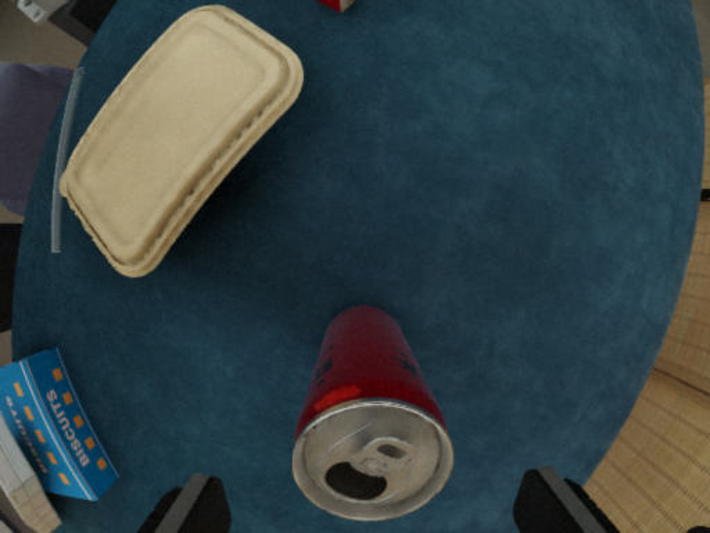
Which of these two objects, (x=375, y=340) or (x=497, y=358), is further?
(x=497, y=358)

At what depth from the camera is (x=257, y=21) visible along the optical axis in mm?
220

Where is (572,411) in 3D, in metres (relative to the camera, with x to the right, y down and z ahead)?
(0.208, 0.139, 0.248)

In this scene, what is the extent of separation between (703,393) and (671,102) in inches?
28.99

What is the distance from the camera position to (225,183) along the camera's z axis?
232 millimetres

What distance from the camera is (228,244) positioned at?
23.6cm

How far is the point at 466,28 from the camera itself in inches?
8.69

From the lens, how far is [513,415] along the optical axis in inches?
9.74

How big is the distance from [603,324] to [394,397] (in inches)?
10.26

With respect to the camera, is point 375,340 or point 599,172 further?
point 599,172

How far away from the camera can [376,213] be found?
234 mm

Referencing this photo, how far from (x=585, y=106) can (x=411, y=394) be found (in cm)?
29.7

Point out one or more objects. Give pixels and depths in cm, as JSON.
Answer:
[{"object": "red soda can", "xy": [376, 472], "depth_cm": 9.9}, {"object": "straw", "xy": [74, 90], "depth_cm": 21.5}]

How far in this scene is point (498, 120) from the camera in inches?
8.96

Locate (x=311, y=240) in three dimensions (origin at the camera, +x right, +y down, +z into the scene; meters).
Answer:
(-0.031, -0.018, 0.236)

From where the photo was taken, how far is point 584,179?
23.1cm

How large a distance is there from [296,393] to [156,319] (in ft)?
0.437
